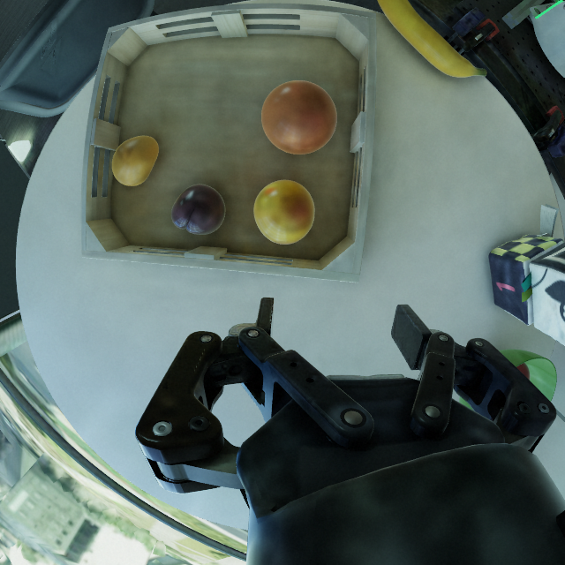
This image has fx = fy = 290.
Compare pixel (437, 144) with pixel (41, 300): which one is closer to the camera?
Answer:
pixel (437, 144)
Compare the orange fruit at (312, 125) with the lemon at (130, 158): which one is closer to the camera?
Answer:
orange fruit
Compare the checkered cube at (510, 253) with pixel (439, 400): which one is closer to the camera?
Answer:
pixel (439, 400)
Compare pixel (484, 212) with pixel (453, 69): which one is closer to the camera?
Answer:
pixel (453, 69)
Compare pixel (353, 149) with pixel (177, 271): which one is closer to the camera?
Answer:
pixel (353, 149)
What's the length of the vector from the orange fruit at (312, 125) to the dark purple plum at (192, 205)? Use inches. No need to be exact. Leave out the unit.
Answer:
5
